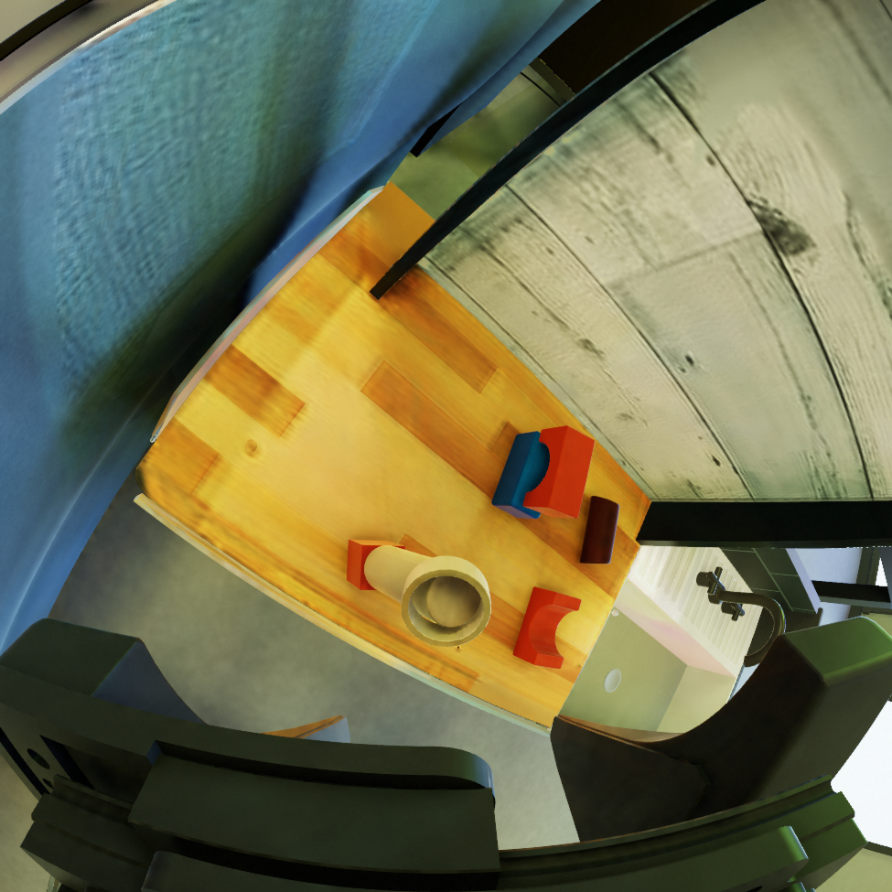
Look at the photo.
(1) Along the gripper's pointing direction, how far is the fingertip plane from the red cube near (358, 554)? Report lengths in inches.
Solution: Around 5.9 in to go.
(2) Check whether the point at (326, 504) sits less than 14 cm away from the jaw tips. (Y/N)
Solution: N
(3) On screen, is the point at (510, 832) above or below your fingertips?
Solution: The point at (510, 832) appears below the fingertips in the photo.
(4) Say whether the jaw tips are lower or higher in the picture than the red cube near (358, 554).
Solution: The jaw tips are lower in the picture.
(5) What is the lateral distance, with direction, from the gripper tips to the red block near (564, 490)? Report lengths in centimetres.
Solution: 8.2 cm to the right.
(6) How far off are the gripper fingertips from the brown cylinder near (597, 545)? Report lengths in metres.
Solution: The fingertips are 0.275 m from the brown cylinder near (597, 545).
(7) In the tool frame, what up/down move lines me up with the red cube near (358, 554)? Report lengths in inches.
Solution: In the end effector's frame, the vertical correction needed to align with the red cube near (358, 554) is 0.7 in down.
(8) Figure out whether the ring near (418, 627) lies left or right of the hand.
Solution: For the ring near (418, 627), it's left.
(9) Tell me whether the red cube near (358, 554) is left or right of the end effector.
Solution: The answer is left.
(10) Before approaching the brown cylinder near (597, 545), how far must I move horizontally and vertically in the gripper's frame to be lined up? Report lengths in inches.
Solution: The in-plane displacement from the gripper axis to the brown cylinder near (597, 545) amounts to 5.0 in to the right and 2.5 in down.
